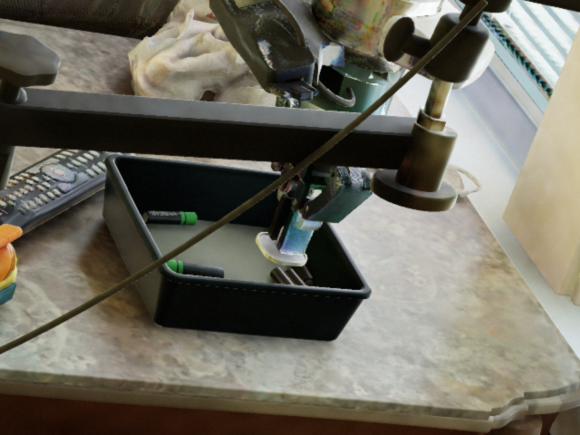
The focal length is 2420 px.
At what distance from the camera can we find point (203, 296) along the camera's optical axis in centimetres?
174.3

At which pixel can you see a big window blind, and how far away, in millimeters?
(532, 63), 2278 millimeters

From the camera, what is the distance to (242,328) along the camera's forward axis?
5.833 ft

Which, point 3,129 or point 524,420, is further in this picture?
point 524,420

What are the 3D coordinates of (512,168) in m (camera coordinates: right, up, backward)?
(0.212, 0.047, -2.311)

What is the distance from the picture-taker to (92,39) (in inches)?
84.04

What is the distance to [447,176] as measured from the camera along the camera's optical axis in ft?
6.942

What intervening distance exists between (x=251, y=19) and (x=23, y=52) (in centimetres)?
61.3

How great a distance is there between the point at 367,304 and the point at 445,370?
8.9 cm

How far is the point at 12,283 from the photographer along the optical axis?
169.0 cm

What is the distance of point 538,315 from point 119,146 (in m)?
0.915

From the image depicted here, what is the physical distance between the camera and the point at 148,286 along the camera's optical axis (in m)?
1.762

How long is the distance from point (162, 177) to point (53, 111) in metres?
0.798

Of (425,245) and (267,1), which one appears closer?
(267,1)

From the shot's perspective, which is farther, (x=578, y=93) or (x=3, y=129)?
(x=578, y=93)

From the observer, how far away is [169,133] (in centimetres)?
110.9

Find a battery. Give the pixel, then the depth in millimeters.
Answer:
(179, 217), 1875 millimeters

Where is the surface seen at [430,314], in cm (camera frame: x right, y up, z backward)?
(11.0, -7.7, -190.6)

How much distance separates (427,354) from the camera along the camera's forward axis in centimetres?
185.0
